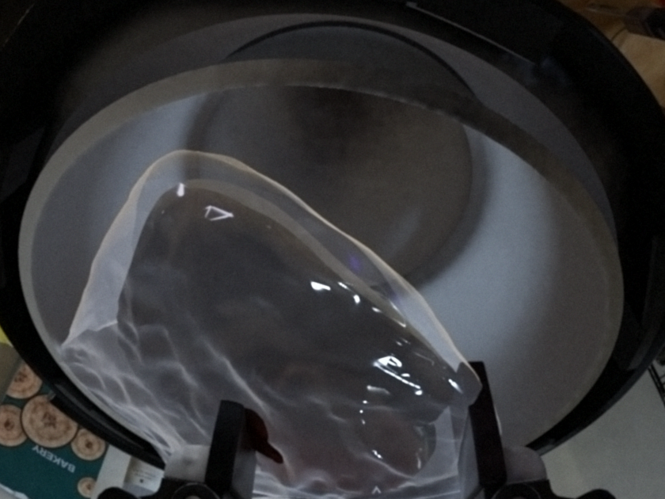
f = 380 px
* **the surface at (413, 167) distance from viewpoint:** 0.238 m
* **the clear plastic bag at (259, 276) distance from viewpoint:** 0.078 m
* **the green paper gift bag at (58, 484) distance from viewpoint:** 0.439 m
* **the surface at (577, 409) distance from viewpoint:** 0.143 m
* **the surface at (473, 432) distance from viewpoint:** 0.083 m
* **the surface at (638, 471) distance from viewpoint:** 1.067 m
